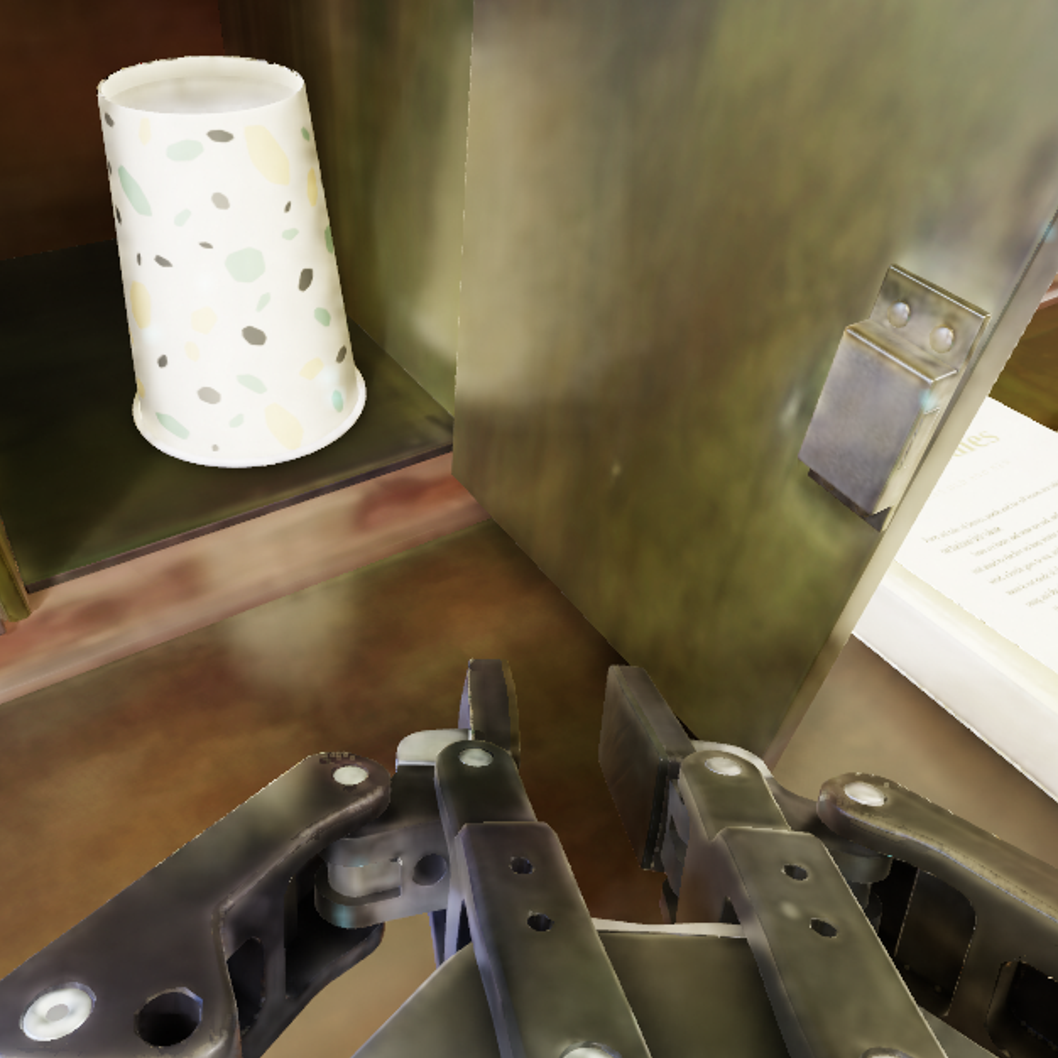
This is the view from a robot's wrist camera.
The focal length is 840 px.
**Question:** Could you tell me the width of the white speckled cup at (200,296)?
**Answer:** 0.069 meters

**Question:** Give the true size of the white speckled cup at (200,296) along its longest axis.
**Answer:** 0.134 meters

